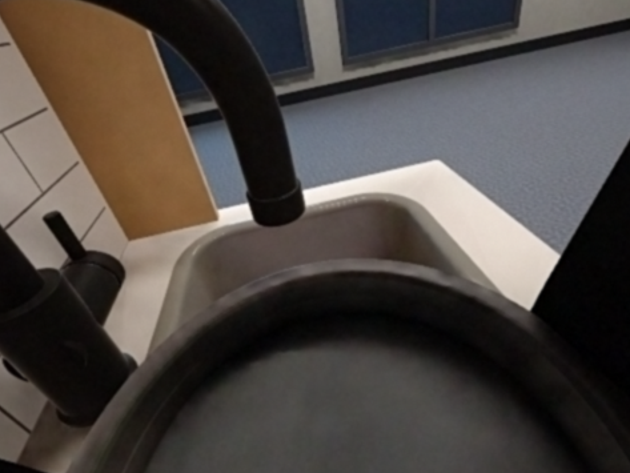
1. How far into the scene is the tap lever at (101, 257), counting from the camera? Reply in plain English.
The distance from the camera to the tap lever at (101, 257) comes out to 17 centimeters.
2. Can you measure the surface at (401, 241) to the tap lever at (101, 257)? Reply in plain English.
The surface at (401, 241) and the tap lever at (101, 257) are 19 centimeters apart.
3. Of the two, the surface at (401, 241) and the surface at (260, 352), which is closest to the camera? Reply in plain English.
Looking at the surface at (401, 241) and the surface at (260, 352), the camera sits closer to the surface at (260, 352).
4. camera to the surface at (120, 271) distance pls
Reply in plain English.
The distance between the lens and the surface at (120, 271) is 18 centimeters.
5. Tell me the distance between the surface at (498, 189) and the surface at (354, 229). Reply in plain English.
Taking depth into account, the surface at (498, 189) and the surface at (354, 229) are 132 centimeters apart.
6. is the surface at (49, 80) further away than 50 centimeters from cam
no
7. Distance between the surface at (49, 80) and the surface at (260, 352) please
Reply in plain English.
Going straight from the surface at (49, 80) to the surface at (260, 352) covers 24 centimeters.
